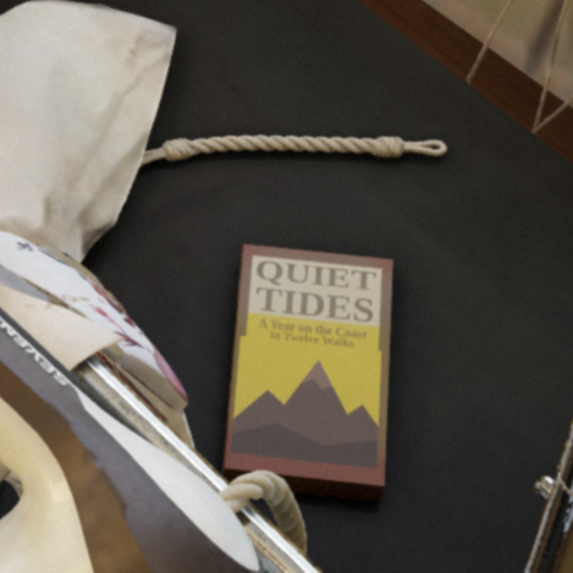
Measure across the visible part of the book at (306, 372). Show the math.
Actual size ≈ 10.5 cm
Opposite edges: (232, 366), (388, 379)
Size in pixels = sqrt((388 - 232)^2 + (379 - 366)^2) = 157 px
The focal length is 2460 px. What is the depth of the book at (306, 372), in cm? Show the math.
Depth = focal length * actual size / size in pixels = 2460 * 10.5 / 157 = 164.5 cm
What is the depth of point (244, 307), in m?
1.704
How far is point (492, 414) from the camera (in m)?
1.668
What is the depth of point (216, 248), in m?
1.761
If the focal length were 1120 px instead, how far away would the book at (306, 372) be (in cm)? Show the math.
Depth = focal length * actual size / size in pixels = 1120 * 10.5 / 157 = 74.9 cm
